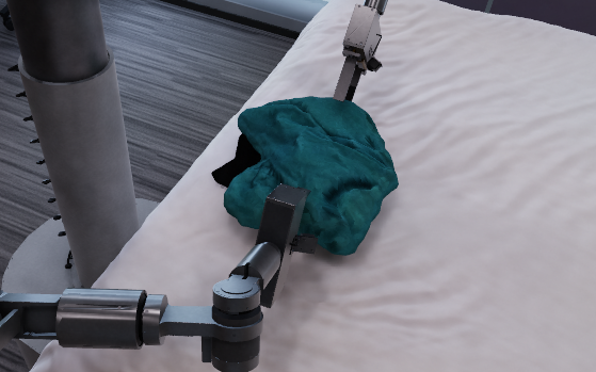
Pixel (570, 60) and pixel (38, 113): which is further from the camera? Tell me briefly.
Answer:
Between pixel (570, 60) and pixel (38, 113), the one lying at greater depth is pixel (570, 60).
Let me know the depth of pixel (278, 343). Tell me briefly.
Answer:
Measured from the camera, pixel (278, 343) is 93.5 cm away.
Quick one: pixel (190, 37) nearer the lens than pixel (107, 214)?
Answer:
no
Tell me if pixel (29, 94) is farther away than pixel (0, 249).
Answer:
no
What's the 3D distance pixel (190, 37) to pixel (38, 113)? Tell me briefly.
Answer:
The segment joining pixel (190, 37) and pixel (38, 113) has a length of 186.0 cm.
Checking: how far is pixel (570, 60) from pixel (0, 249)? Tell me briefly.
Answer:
As the crow flies, pixel (570, 60) to pixel (0, 249) is 175.1 cm.
